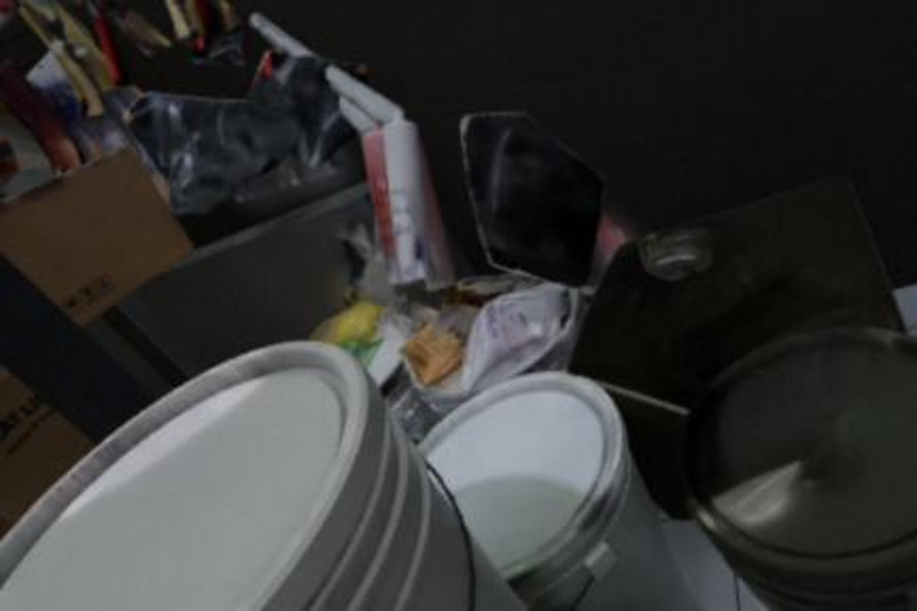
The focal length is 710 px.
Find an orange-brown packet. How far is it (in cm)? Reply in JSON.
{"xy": [431, 342], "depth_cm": 108.9}
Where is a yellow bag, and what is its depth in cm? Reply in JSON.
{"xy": [353, 321], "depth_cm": 127.1}
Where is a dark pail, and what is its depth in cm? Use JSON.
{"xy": [799, 467], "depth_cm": 68.4}
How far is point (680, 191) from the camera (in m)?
1.262
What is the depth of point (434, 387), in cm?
108.7
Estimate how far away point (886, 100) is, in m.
1.108
